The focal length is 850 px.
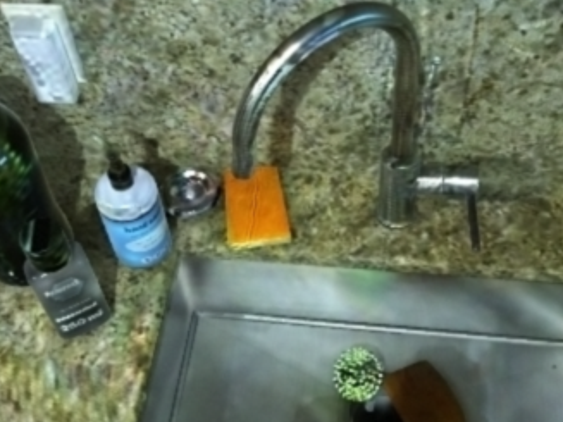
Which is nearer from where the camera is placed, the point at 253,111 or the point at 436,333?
the point at 253,111

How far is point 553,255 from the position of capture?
98.8 cm

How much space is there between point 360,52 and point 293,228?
0.772 feet

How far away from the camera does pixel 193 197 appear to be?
1060 millimetres

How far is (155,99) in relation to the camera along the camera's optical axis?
3.293ft

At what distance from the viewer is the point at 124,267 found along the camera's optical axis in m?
1.011

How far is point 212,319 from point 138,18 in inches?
16.85

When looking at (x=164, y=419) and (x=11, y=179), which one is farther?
(x=164, y=419)

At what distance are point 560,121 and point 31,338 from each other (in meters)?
0.640

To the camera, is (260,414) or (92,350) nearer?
(92,350)

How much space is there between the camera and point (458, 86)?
930 millimetres

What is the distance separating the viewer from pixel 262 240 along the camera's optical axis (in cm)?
100.8

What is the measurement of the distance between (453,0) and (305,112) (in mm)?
225

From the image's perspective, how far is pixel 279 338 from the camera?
1122 millimetres

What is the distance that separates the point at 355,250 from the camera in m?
1.007

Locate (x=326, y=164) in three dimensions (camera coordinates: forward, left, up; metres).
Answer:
(1.063, -0.055, 0.058)

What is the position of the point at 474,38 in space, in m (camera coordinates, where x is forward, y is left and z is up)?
(0.873, -0.194, 0.173)
